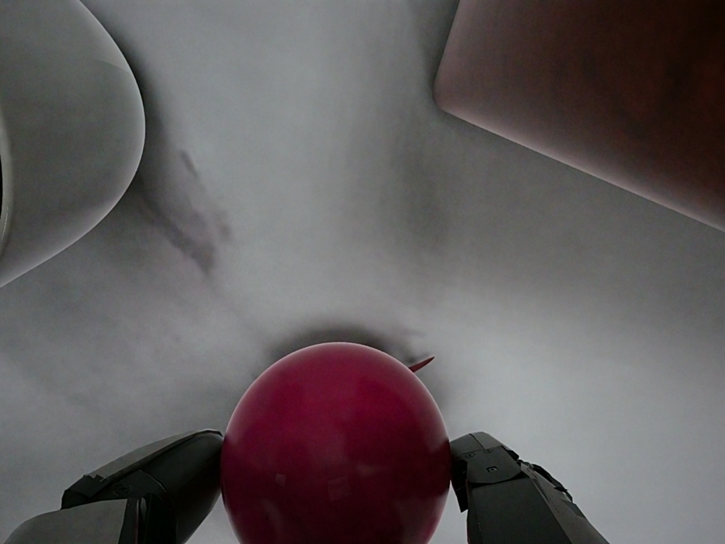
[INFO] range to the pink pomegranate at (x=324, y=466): 11 centimeters.
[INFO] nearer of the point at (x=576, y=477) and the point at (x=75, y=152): The point at (x=75, y=152).
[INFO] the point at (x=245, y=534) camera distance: 12 centimeters.
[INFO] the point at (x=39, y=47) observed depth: 8 centimeters.
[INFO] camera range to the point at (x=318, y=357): 13 centimeters.
